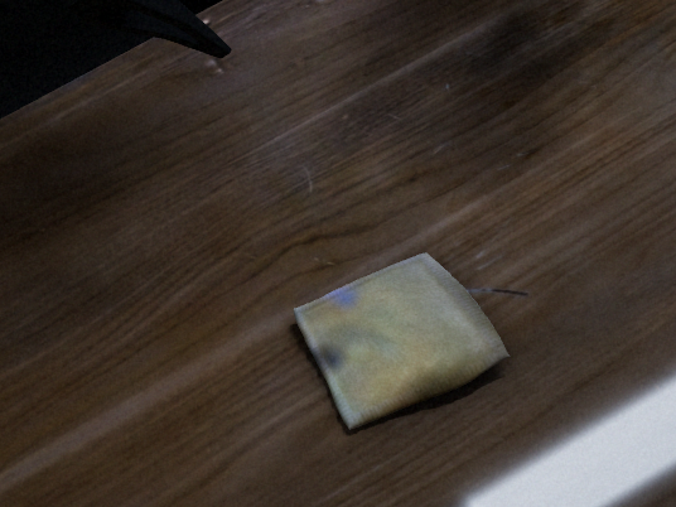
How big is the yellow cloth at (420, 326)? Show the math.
True size ≈ 10.0 cm
Edge pixels: (322, 373), (476, 301)
Size in the image = sqrt((476 - 322)^2 + (373 - 301)^2) = 170 px
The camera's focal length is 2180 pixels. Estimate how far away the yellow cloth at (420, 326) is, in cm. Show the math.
Distance = focal length * true size / size in the image = 2180 * 10.0 / 170 = 128.2 cm
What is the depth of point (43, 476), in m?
1.267
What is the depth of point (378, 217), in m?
1.337
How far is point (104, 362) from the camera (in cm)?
129.9
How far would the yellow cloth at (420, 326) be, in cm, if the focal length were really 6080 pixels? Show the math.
Distance = focal length * true size / size in the image = 6080 * 10.0 / 170 = 357.6 cm
